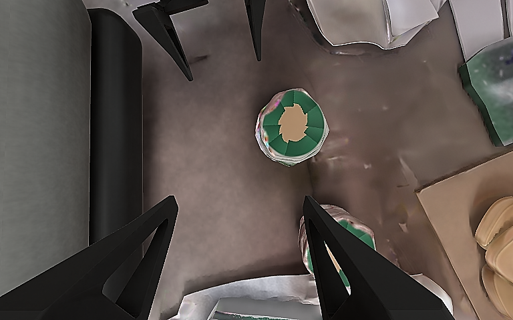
Can you confirm the jaws are lined up with the green wafer packet at pixel (x=296, y=131) to within 0.029 m?
Answer: No.
Please find the distance between point (x=470, y=200) and the gripper's fingertips. In m, please. Just the number.
Answer: 0.398
What side-to-side motion aligns the claw with point (x=333, y=3) (m)?
Answer: right 0.127
How far ahead of the fingertips is the green wafer packet at pixel (x=296, y=131), measured along the gripper's pointing direction (m)? Just the number.
Answer: 0.122
I need to line up with point (x=107, y=18). How far sideways (m)?
Answer: left 0.169
